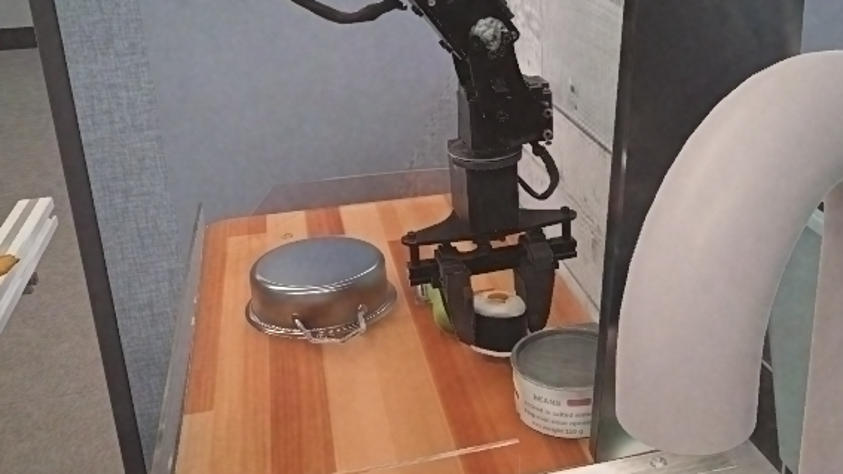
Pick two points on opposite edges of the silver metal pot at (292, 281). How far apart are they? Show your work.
Real size ≈ 9.4 cm
Edges: (249, 285), (396, 293)
Size in pixels = √((396 - 249)² + (293 - 285)²) = 147 px
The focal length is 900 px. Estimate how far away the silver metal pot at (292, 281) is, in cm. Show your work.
Depth = focal length × real size / size in pixels = 900 × 9.4 / 147 = 57.6 cm
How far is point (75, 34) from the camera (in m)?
0.759
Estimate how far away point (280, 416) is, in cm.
47.8
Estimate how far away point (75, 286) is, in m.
1.838
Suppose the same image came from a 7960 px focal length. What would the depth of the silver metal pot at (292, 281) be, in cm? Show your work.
Depth = focal length × real size / size in pixels = 7960 × 9.4 / 147 = 509.0 cm
